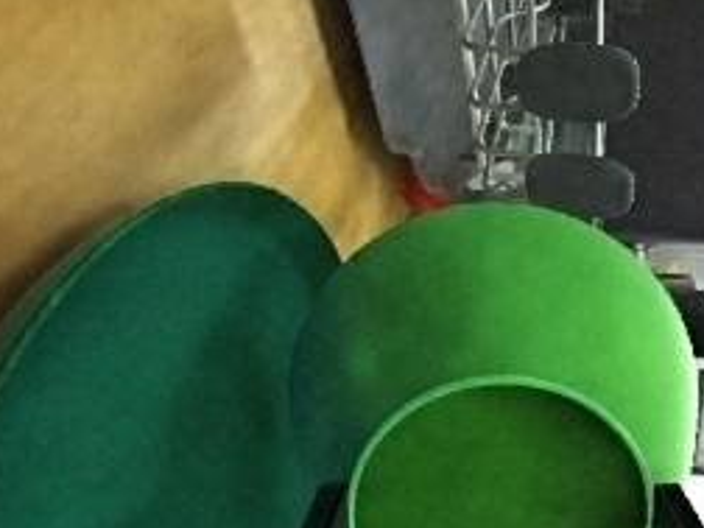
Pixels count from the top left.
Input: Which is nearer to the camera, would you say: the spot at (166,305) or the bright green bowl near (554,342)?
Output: The bright green bowl near (554,342)
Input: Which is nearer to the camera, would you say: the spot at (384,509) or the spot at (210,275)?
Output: The spot at (384,509)
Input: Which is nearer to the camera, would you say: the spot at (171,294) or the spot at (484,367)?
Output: The spot at (484,367)
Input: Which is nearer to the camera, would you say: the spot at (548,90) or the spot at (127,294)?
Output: The spot at (127,294)
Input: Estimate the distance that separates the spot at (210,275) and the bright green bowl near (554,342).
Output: 11.2 centimeters
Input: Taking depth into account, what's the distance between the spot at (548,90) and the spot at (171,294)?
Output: 18.6 centimeters
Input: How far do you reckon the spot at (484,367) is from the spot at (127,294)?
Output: 9.7 centimeters
